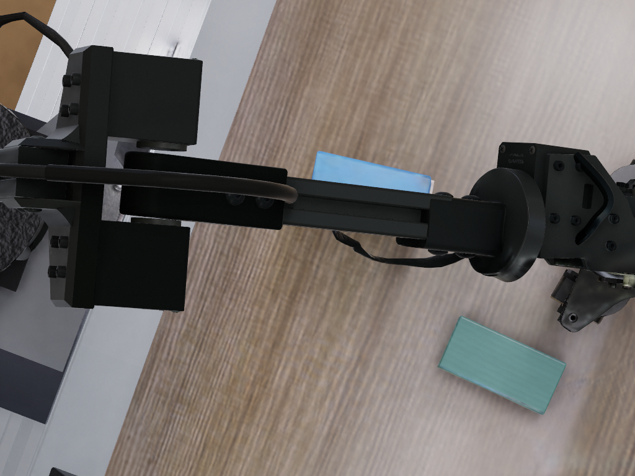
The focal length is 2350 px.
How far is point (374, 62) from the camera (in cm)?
127.7
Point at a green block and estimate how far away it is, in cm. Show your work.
Pixel: (500, 375)
Endpoints: (448, 340), (555, 389)
Size in the image = √((555 - 448)² + (389 - 340)²) = 118 px
Real size ≈ 6.2 cm
Distance = focal length · real size / size in the image = 2350 · 6.2 / 118 = 123.5 cm
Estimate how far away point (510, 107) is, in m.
1.27
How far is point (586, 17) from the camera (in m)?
1.27
